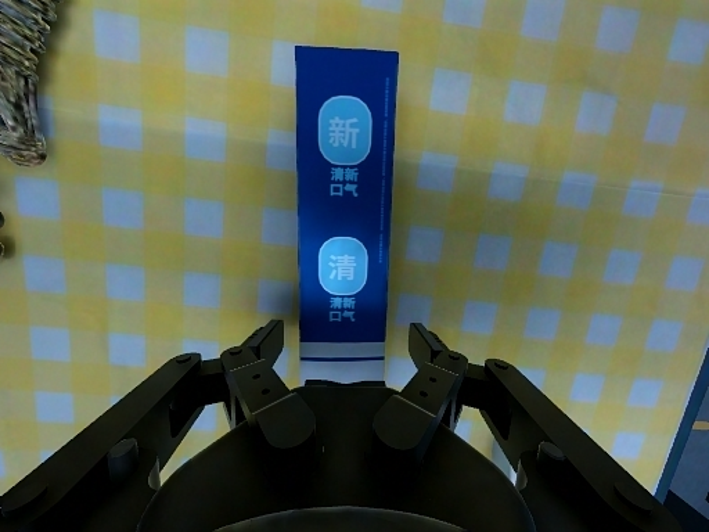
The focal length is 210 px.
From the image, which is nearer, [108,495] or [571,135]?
[108,495]

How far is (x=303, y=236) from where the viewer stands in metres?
0.117

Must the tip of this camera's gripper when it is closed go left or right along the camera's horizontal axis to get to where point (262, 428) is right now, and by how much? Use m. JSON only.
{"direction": "left", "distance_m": 0.017}

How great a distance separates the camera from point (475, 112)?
150mm

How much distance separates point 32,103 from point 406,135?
0.245 m

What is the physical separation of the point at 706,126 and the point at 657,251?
9.6 centimetres

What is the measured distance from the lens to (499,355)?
17.8cm

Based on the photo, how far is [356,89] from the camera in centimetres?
10.7

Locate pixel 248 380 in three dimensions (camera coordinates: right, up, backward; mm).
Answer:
(-36, -38, -70)

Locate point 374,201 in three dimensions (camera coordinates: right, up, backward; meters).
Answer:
(0.011, 0.036, -0.116)

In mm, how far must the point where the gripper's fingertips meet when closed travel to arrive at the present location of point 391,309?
42

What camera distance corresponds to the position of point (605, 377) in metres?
0.185

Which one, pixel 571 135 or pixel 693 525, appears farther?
pixel 693 525

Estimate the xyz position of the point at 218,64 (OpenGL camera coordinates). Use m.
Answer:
(-0.091, 0.134, -0.139)

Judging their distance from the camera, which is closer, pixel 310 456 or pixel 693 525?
pixel 310 456

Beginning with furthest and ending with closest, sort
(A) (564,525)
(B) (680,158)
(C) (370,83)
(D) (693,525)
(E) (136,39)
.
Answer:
(D) (693,525) > (B) (680,158) > (E) (136,39) > (C) (370,83) > (A) (564,525)

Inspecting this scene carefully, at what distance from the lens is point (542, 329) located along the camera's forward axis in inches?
6.93

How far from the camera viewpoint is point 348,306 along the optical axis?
0.403 ft

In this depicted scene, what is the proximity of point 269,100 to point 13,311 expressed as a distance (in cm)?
24.6

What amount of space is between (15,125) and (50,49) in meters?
0.055

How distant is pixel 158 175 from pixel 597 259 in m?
0.342

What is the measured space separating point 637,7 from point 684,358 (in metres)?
0.280

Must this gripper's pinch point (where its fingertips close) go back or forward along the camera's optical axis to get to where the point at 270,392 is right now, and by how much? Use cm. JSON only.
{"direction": "back", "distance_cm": 8.3}

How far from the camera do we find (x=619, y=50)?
0.148 m

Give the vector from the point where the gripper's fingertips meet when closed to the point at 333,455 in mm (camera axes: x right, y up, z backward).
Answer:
(0, -2, 95)

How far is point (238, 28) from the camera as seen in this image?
13.7 cm

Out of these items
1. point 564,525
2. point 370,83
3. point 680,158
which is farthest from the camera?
point 680,158
